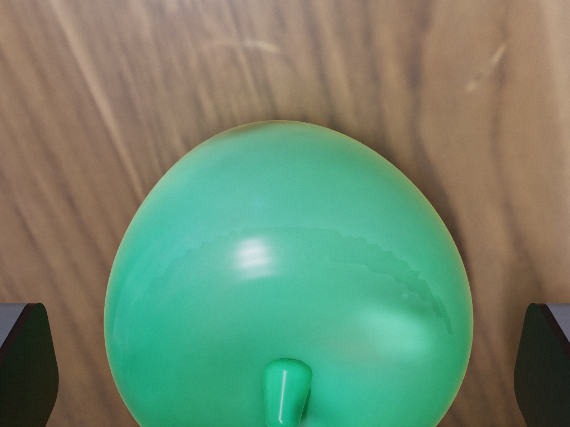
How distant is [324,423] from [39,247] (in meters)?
0.10

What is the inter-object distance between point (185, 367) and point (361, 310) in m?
0.03

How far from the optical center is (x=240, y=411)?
4.64 inches

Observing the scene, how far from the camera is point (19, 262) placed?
18.2 centimetres

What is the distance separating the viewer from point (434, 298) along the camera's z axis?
0.356 feet

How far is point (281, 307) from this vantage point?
0.344 ft

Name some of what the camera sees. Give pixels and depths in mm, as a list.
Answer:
- green apple (252, 302): 104 mm

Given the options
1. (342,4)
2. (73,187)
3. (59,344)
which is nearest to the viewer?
(342,4)

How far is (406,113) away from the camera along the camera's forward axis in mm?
163

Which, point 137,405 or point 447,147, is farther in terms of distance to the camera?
point 447,147

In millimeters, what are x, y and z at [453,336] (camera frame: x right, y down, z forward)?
(28, 21, 112)

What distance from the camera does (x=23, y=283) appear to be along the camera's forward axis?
7.29 inches

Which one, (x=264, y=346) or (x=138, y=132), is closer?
(x=264, y=346)

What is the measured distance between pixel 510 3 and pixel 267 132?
2.72 inches

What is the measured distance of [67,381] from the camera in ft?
0.66

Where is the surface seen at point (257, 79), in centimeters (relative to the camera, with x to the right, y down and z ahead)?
(-0.7, -3.2, 15.9)

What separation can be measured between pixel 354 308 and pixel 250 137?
0.04 m

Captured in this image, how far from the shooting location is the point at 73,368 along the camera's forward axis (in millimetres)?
199
